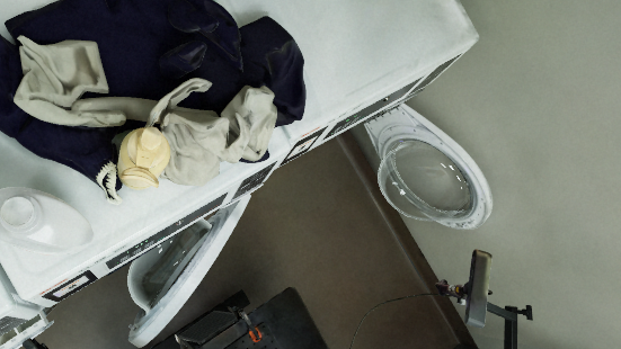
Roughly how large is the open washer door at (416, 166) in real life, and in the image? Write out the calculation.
Real span: about 59.2 cm
Opposite edges: (370, 120), (477, 227)
Span in the image = sqrt((477 - 370)^2 + (227 - 120)^2) = 151 px
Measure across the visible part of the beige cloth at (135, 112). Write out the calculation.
Real span: about 50.7 cm
Opposite edges: (20, 83), (267, 147)
Span in the image = sqrt((267 - 20)^2 + (147 - 83)^2) = 255 px
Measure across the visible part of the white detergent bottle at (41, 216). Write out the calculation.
Real span: about 11.0 cm
Opposite edges: (30, 252), (49, 193)
Span in the image = sqrt((49 - 30)^2 + (252 - 193)^2) = 62 px
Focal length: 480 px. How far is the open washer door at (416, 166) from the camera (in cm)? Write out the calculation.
Depth = focal length * real span / span in the image = 480 * 59.2 / 151 = 188.2 cm
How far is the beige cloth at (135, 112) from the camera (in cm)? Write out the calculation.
Depth = focal length * real span / span in the image = 480 * 50.7 / 255 = 95.4 cm
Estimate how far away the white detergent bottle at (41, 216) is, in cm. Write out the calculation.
Depth = focal length * real span / span in the image = 480 * 11.0 / 62 = 85.2 cm
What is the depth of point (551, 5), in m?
1.283
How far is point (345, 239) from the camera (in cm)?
242.2
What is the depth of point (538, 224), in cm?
169.6
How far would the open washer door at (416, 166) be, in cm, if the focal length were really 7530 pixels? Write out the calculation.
Depth = focal length * real span / span in the image = 7530 * 59.2 / 151 = 2952.2 cm
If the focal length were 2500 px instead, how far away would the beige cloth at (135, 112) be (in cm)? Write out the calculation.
Depth = focal length * real span / span in the image = 2500 * 50.7 / 255 = 497.1 cm
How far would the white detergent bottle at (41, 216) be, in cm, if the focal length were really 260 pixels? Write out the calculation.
Depth = focal length * real span / span in the image = 260 * 11.0 / 62 = 46.1 cm
